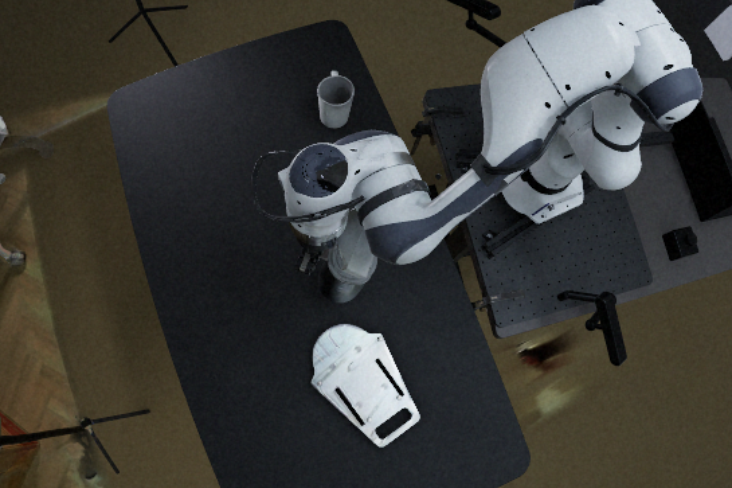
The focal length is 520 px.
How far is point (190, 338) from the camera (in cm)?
109.5
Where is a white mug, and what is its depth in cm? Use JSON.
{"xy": [336, 86], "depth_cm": 114.5}
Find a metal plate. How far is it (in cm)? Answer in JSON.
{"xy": [348, 367], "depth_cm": 111.2}
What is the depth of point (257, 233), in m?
1.152
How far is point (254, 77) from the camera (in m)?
1.212
